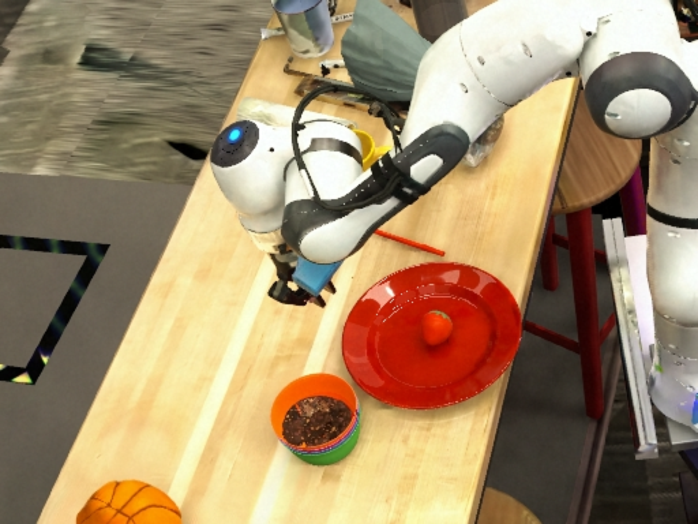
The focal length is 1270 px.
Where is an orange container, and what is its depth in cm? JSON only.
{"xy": [301, 385], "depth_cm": 175.0}
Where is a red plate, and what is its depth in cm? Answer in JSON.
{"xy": [447, 369], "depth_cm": 177.7}
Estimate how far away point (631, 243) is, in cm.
208.4
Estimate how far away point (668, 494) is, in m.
2.645
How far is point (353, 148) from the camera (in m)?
1.523
